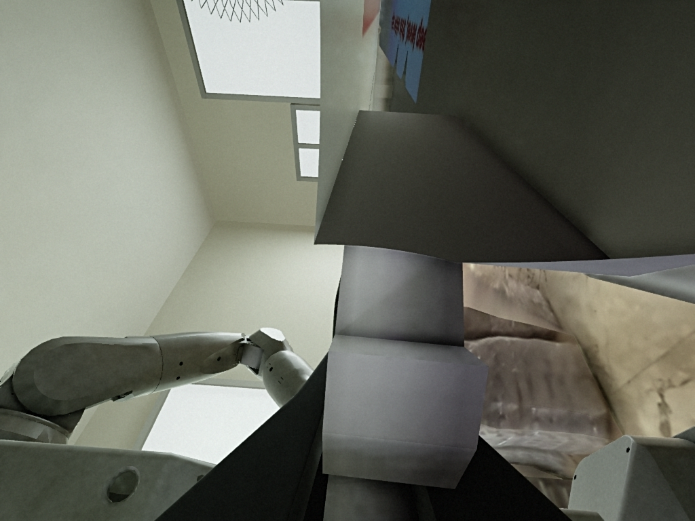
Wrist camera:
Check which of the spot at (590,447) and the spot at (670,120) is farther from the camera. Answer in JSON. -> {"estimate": "spot at (590,447)"}
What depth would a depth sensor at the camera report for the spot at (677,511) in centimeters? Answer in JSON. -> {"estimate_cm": 48.5}
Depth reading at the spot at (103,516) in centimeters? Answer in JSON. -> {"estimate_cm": 28.2}
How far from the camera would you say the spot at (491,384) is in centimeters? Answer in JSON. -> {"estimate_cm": 108.7}
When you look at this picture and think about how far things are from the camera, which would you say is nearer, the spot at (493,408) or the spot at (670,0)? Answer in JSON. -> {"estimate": "spot at (670,0)"}
